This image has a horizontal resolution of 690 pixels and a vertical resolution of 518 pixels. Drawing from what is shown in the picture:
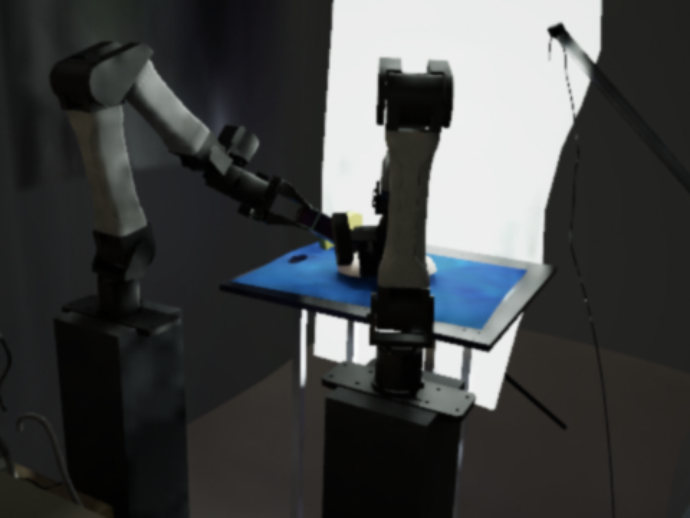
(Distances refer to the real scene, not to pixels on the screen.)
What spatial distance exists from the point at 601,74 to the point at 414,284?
2.664 ft

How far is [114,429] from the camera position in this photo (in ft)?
3.590

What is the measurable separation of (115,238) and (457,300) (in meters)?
0.592

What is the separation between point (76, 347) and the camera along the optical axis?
1.090m

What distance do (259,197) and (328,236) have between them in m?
0.146

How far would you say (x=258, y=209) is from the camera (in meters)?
1.242

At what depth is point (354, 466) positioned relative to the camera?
880 mm

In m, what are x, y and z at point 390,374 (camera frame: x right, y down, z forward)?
(0.058, 0.147, 0.867)

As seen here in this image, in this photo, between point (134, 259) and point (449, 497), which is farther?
point (134, 259)

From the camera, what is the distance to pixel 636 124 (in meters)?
1.444

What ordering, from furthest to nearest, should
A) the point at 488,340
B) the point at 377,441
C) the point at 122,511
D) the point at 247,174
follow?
1. the point at 247,174
2. the point at 122,511
3. the point at 488,340
4. the point at 377,441

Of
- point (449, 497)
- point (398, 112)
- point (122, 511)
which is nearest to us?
point (398, 112)

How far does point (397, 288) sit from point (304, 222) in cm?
40.9

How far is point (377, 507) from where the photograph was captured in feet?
2.879

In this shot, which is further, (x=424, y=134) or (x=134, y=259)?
(x=134, y=259)

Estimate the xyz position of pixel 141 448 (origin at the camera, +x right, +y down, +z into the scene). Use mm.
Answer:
(-332, 309, 1125)

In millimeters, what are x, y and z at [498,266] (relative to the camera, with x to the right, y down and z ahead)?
(326, 17, 1439)

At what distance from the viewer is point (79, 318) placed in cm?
110.3

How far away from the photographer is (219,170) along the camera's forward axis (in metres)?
1.204

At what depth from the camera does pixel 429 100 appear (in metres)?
0.795

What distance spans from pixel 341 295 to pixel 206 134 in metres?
0.366

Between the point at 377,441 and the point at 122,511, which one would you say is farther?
the point at 122,511

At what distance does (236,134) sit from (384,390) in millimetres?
605
